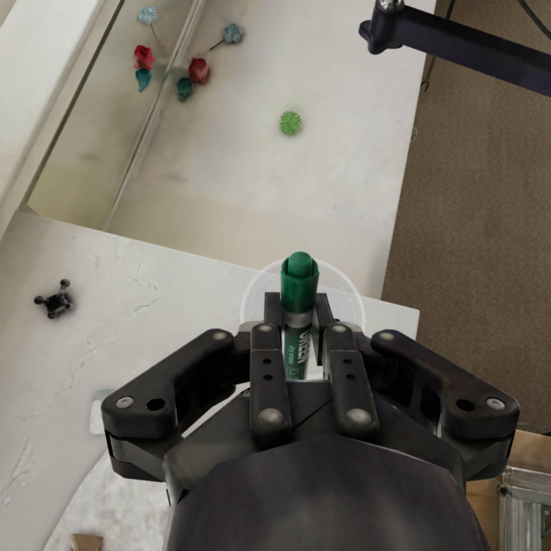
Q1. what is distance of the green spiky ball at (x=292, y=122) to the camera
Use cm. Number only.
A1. 71.0

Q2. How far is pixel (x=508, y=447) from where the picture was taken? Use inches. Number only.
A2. 5.2

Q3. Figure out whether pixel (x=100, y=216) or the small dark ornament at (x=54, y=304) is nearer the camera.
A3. small dark ornament at (x=54, y=304)

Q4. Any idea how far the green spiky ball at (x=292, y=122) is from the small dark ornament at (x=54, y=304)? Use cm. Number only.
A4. 48.2

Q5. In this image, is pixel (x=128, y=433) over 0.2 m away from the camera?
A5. nope

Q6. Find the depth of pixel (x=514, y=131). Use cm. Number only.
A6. 177.2

